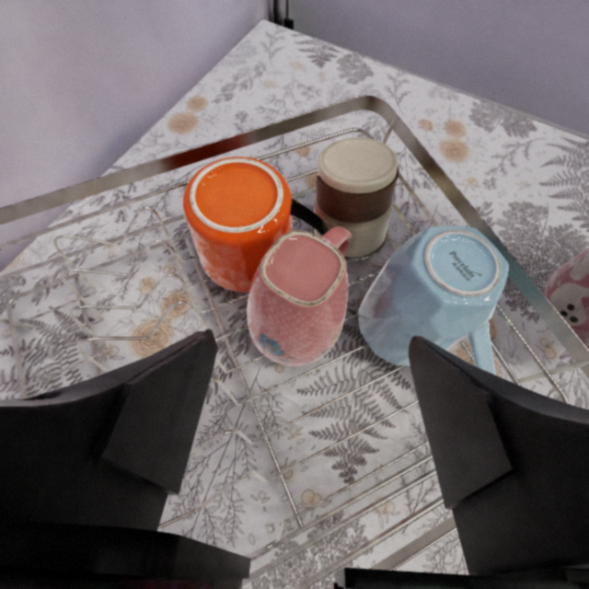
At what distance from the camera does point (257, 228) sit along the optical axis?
0.788ft

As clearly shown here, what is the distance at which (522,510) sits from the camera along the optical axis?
73 mm

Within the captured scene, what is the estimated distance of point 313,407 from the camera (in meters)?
0.303

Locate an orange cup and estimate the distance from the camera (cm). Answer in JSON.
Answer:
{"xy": [243, 222], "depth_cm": 24.6}

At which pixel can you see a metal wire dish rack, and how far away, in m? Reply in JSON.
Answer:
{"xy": [573, 348], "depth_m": 0.219}

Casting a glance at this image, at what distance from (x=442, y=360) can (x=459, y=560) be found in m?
0.252

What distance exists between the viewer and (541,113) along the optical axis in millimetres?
516

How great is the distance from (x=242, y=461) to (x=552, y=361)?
1.014 feet

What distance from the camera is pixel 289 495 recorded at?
0.824 feet

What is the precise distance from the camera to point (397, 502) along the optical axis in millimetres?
276

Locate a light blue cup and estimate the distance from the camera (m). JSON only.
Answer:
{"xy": [465, 272], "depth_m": 0.204}

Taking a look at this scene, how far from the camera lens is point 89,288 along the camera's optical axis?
34.4 centimetres

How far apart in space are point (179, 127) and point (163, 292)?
235mm

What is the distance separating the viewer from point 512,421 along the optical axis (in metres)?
0.075

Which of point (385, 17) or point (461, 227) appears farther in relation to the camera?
point (385, 17)

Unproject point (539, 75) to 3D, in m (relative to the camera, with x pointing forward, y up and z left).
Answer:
(0.480, 0.314, -0.352)

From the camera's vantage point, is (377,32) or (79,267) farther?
(377,32)

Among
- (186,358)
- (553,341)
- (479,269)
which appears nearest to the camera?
(186,358)

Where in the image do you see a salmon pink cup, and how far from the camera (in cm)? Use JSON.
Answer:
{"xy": [310, 310], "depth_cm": 20.0}

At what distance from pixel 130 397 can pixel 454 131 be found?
505 millimetres

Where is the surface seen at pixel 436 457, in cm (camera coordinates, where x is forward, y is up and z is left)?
(11.8, -5.8, -5.0)
